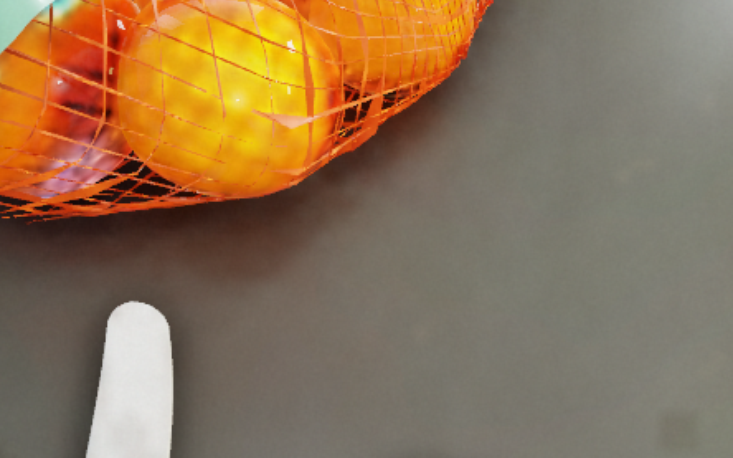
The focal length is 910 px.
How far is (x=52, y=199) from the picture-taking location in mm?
207

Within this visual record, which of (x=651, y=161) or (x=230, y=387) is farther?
(x=651, y=161)

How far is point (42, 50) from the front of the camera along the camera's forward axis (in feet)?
0.652

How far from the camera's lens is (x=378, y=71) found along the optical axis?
0.781 ft

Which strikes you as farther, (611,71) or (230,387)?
(611,71)

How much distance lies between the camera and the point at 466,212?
9.66 inches

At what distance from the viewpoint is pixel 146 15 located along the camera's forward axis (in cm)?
20.5

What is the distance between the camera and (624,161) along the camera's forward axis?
26.3cm

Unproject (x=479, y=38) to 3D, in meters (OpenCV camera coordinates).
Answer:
(0.036, -0.060, 0.281)

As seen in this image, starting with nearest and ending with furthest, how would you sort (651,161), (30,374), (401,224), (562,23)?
(30,374) < (401,224) < (651,161) < (562,23)

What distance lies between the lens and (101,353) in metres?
0.211

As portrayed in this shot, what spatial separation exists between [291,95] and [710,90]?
15.4cm

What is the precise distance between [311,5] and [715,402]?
0.146 meters

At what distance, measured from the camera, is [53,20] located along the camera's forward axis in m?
0.202

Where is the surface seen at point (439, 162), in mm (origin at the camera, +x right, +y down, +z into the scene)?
(21, -19, 253)

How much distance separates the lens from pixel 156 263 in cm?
22.5

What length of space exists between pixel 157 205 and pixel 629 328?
122 mm

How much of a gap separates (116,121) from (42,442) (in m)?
0.070

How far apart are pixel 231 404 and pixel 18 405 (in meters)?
0.045

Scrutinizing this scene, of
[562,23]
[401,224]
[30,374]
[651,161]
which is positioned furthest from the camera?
[562,23]

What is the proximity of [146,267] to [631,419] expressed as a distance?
12.4 centimetres

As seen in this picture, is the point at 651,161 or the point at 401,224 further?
the point at 651,161

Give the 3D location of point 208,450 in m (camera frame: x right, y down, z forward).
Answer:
(-0.034, 0.048, 0.202)
